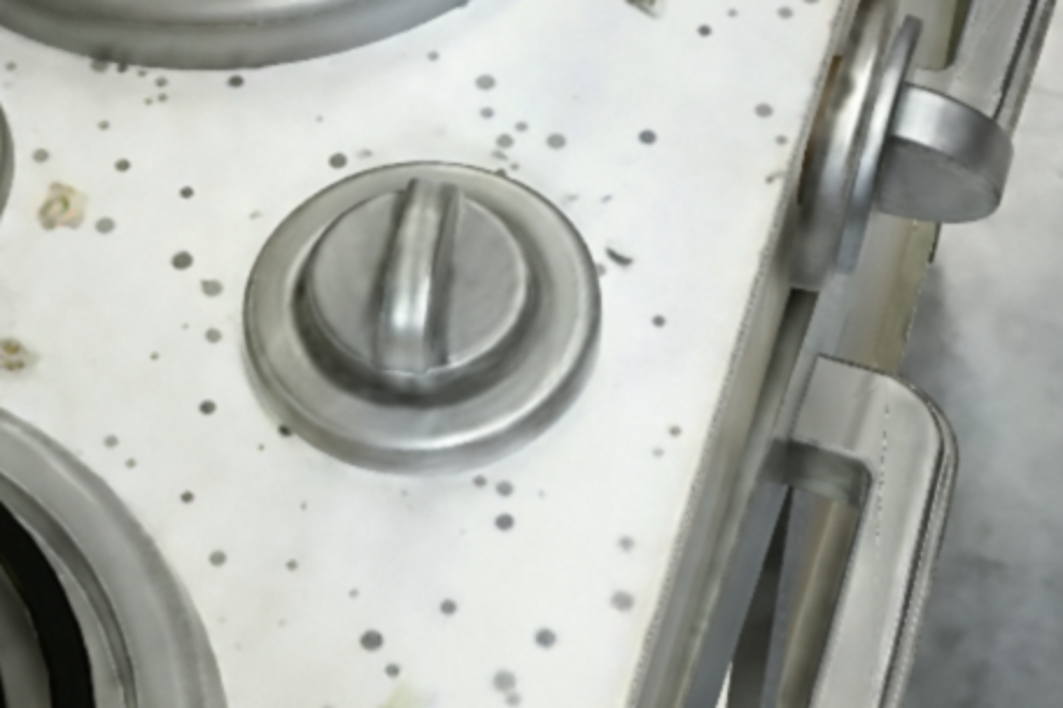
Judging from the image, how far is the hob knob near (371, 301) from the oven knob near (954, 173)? 0.129 meters
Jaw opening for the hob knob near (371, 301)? 0.034 meters
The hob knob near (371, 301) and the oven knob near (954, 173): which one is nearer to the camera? The hob knob
